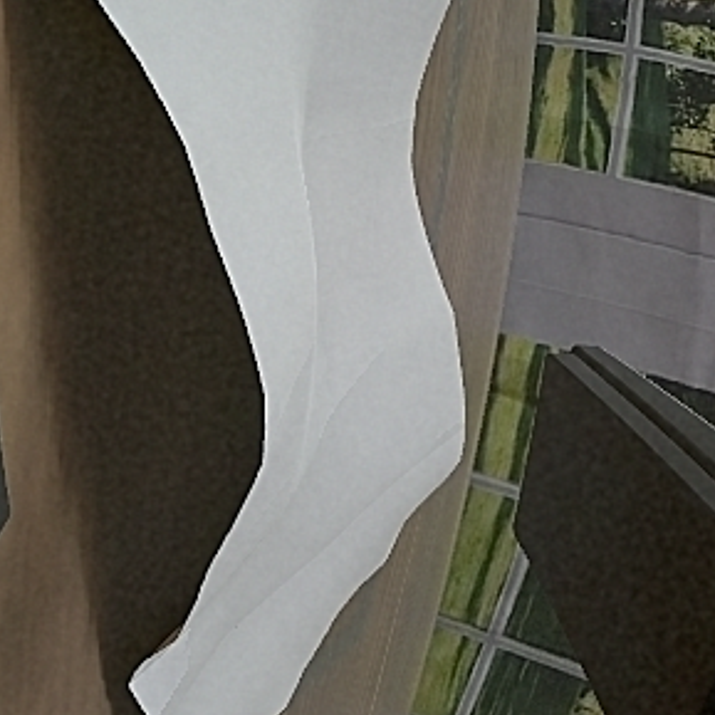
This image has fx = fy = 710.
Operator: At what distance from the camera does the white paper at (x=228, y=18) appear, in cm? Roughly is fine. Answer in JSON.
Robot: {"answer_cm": 12}
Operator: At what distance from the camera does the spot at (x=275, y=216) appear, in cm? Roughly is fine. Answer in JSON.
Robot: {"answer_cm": 12}
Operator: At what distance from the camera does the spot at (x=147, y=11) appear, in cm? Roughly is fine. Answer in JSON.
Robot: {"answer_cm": 10}
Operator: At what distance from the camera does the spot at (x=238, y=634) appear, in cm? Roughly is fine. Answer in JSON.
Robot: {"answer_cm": 21}
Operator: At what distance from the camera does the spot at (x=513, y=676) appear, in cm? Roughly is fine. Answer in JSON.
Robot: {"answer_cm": 58}
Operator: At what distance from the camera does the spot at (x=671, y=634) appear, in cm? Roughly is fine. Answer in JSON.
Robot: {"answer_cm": 5}
